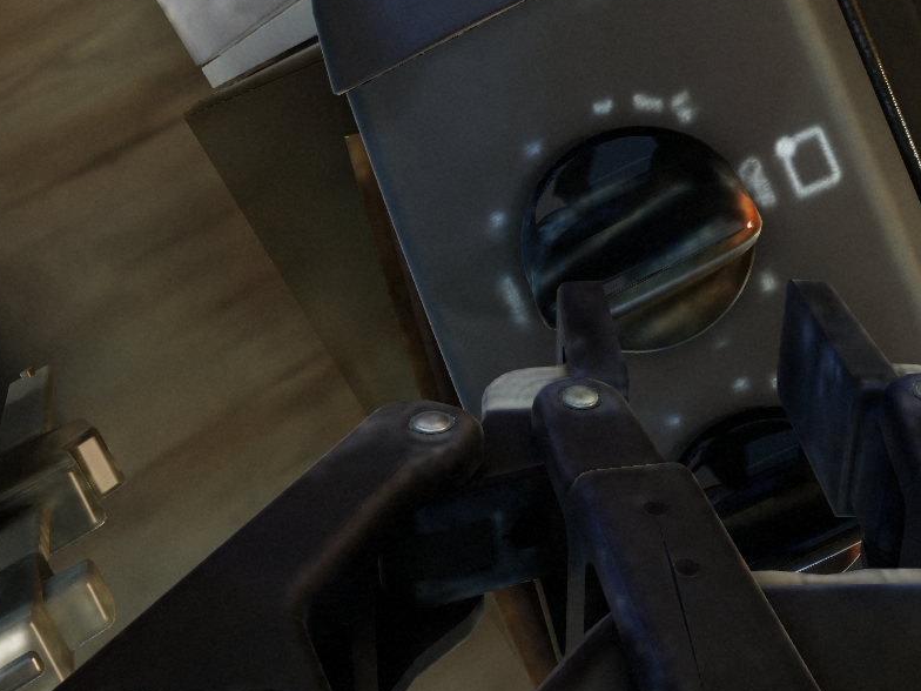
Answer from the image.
gripper-frame offset to the stove control knob located at (597, 208) = left 0.011 metres / up 0.002 metres / forward 0.059 metres
L/R offset from the jaws to the spot at pixel (253, 105) = left 0.160 metres
claw tip to the spot at pixel (255, 79) distance = 0.375 metres
gripper advance to level with the spot at pixel (253, 105) = 0.367 metres
